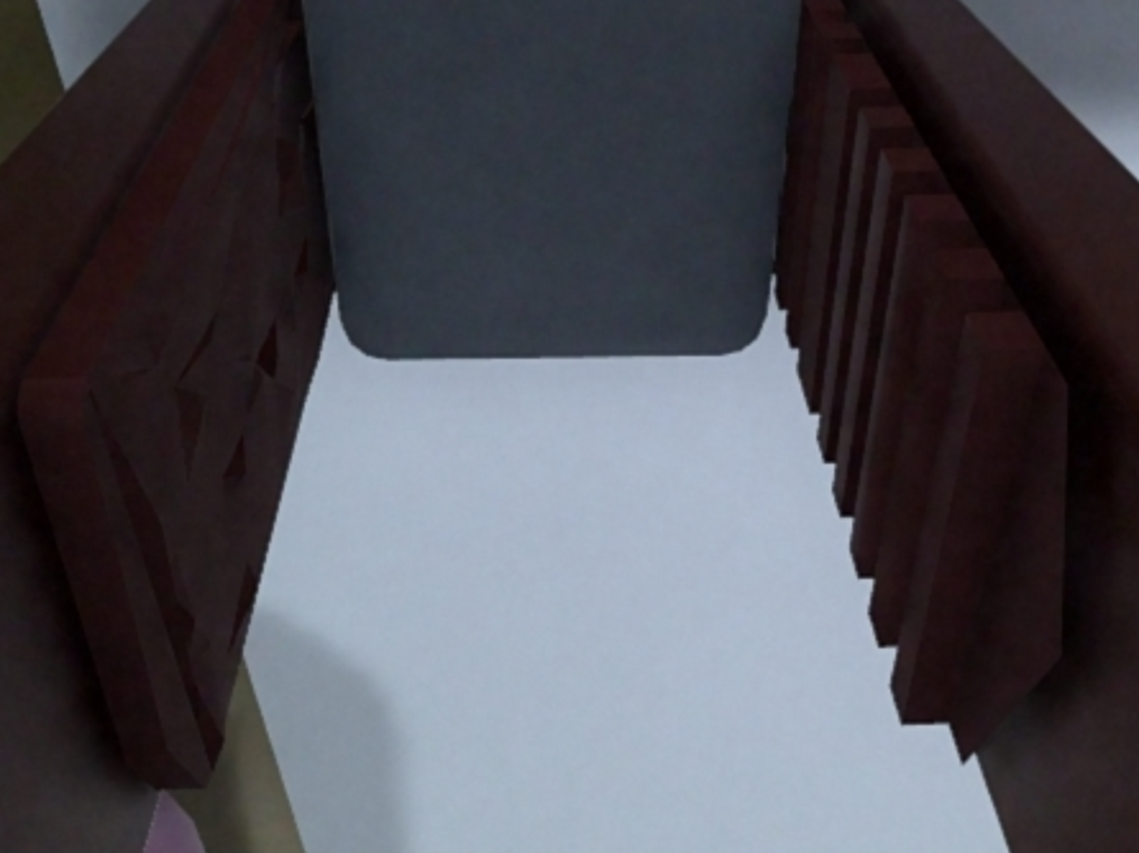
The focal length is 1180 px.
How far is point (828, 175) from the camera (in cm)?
6.0
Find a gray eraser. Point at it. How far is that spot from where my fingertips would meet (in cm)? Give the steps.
Where the fingertips would meet: at (553, 94), depth ≈ 7.8 cm
Gray eraser: at (525, 88), depth ≈ 6.7 cm
Forward = object depth - fingertip depth = 6.7 - 7.8 = -1.1 cm
Right of the fingertips ≈ -0.1 cm
Down from the fingertips ≈ 0.1 cm
Distance = √(forward² + right² + down²) = √((-1.1)² + (-0.1)² + 0.1²) = 1.1 cm
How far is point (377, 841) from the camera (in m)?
0.165
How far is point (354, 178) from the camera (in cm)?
7.0
